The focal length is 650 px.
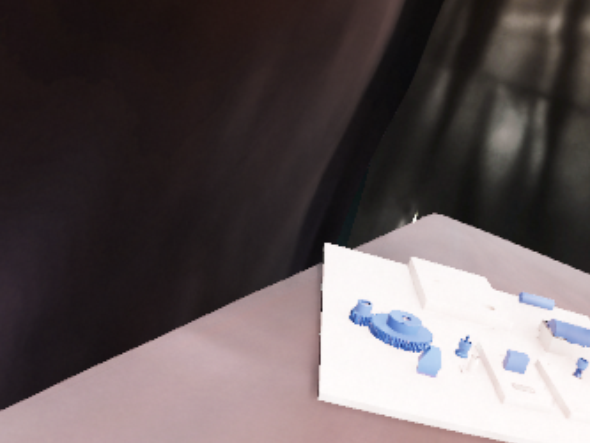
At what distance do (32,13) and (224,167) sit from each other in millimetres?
677

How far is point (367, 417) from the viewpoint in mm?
462

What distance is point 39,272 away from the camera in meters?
0.962

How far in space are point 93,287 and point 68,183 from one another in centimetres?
25.5

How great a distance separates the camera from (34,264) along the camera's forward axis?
37.17 inches

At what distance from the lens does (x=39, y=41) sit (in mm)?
723

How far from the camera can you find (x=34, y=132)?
2.653 ft

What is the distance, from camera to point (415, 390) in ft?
1.664

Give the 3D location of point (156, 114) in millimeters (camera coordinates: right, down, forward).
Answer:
(-221, -172, 1022)

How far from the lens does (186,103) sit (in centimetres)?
107.5

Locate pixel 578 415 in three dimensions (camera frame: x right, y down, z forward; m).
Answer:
(0.247, 0.168, 0.516)

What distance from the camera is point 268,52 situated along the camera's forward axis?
1.189 metres

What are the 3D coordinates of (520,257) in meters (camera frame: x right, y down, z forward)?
(0.393, 0.060, 1.097)

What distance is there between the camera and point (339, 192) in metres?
1.947

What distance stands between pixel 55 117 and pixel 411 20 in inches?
46.97
